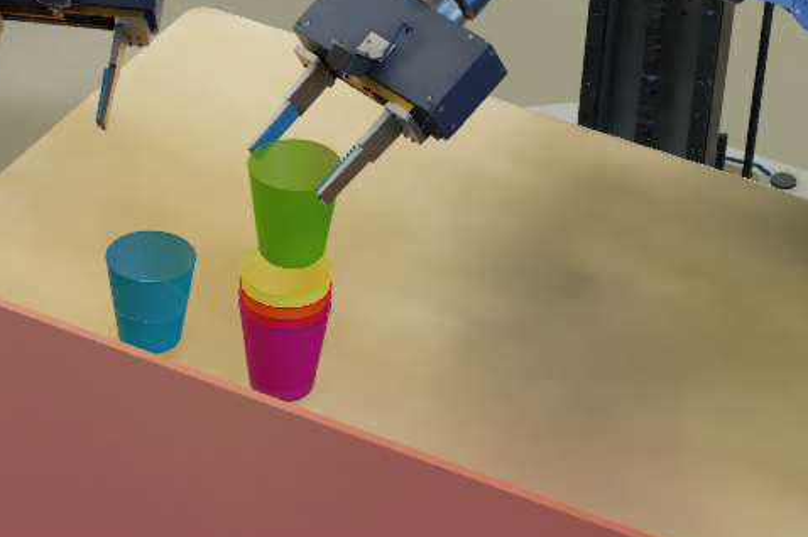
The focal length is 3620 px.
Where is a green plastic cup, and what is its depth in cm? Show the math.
Position in the image: (274, 173)
Edge pixels: (280, 266), (296, 138)
Span in pixels = sqrt((296 - 280)^2 + (266 - 138)^2) = 129 px
Real span ≈ 10.2 cm
Distance from the camera = focal length * real span / span in pixels = 3620 * 10.2 / 129 = 286.2 cm
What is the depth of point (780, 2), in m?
2.96
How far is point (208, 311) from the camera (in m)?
3.05
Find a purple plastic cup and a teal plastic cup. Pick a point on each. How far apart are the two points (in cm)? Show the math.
Purple plastic cup: at (289, 370), depth ≈ 291.9 cm
Teal plastic cup: at (147, 296), depth ≈ 294.6 cm
Difference across the image ≈ 13.0 cm
Depth difference = 294.6 - 291.9 = 2.7 cm
Distance = sqrt(difference across the image^2 + depth difference^2) = sqrt(13.0^2 + 2.7^2) = 13.3 cm
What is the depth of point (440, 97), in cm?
278.4
